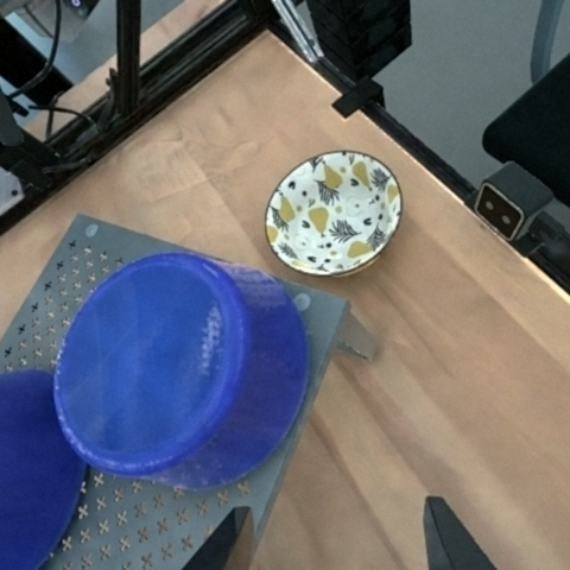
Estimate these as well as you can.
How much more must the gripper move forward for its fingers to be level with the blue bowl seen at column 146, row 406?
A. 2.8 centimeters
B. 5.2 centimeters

B. 5.2 centimeters

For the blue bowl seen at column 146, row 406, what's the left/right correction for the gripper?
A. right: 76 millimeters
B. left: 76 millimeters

B. left: 76 millimeters

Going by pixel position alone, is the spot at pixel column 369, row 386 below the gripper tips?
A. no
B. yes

A. no

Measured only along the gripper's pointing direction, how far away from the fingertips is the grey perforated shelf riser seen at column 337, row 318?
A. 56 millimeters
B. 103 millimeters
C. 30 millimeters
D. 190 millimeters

B. 103 millimeters

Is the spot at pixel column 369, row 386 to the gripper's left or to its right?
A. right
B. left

A. right

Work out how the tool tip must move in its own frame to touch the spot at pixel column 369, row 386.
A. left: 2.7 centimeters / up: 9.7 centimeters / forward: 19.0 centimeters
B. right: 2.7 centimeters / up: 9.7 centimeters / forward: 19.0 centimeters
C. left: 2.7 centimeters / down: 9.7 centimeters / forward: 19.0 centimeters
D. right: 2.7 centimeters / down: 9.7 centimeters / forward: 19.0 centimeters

D. right: 2.7 centimeters / down: 9.7 centimeters / forward: 19.0 centimeters

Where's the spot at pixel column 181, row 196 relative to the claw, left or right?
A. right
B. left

B. left

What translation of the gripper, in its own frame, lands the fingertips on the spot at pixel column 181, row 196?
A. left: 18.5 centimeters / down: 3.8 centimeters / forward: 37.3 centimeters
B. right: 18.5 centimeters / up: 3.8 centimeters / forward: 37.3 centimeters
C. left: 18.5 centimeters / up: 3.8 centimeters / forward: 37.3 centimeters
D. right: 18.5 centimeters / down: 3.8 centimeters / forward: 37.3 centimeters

C. left: 18.5 centimeters / up: 3.8 centimeters / forward: 37.3 centimeters

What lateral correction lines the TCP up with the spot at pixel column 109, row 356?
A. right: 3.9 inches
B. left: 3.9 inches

B. left: 3.9 inches

